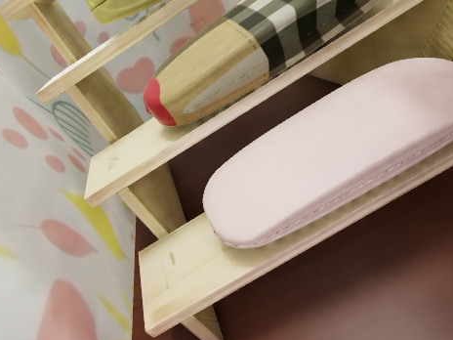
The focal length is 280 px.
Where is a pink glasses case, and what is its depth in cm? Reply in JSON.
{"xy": [265, 174], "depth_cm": 15.4}
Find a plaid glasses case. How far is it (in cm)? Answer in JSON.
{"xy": [285, 27], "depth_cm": 15.4}
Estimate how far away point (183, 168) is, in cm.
39.2
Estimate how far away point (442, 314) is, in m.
0.148
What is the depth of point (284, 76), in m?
0.175
